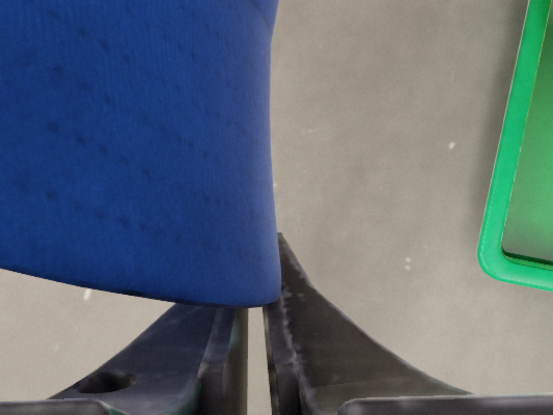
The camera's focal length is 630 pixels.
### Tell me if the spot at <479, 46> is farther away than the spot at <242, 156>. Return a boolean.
True

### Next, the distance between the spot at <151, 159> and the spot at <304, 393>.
Approximately 3.0 cm.

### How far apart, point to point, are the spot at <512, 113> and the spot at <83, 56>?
Approximately 34.7 cm.

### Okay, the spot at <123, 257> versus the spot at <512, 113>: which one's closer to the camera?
The spot at <123, 257>.

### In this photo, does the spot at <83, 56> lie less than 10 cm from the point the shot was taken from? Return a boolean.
True

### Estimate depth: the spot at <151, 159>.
Approximately 6.8 cm.

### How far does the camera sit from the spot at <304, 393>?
Approximately 6.9 cm.

